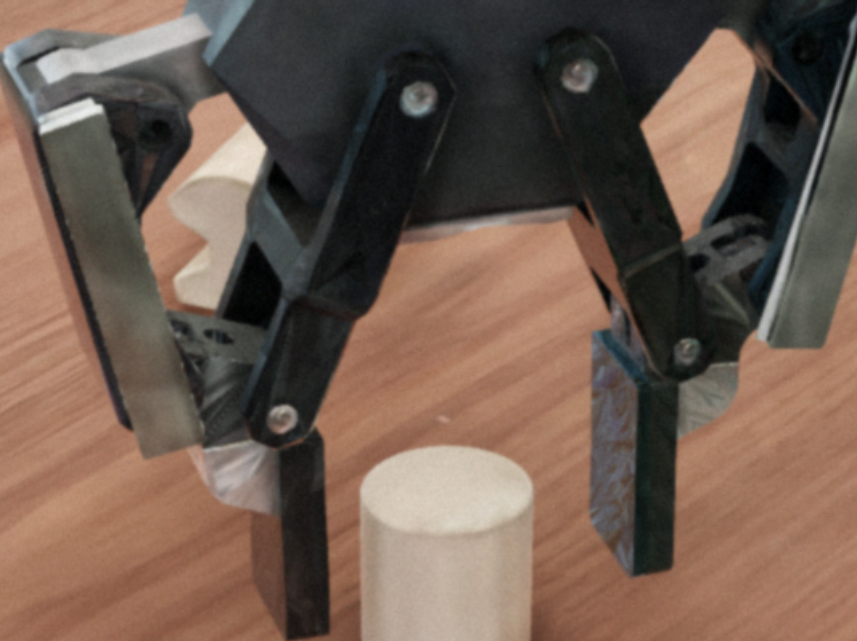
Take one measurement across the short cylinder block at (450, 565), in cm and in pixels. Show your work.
True size ≈ 2.9 cm
Opposite edges: (360, 565), (532, 565)
Size in the image = 532 - 360 = 172 px
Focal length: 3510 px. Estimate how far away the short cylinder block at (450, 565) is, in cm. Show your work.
Depth = focal length * true size / size in the image = 3510 * 2.9 / 172 = 59.2 cm
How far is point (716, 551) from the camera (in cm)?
62.2
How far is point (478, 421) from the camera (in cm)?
66.2
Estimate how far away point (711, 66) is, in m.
0.804
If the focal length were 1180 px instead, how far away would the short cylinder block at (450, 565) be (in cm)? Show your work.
Depth = focal length * true size / size in the image = 1180 * 2.9 / 172 = 19.9 cm
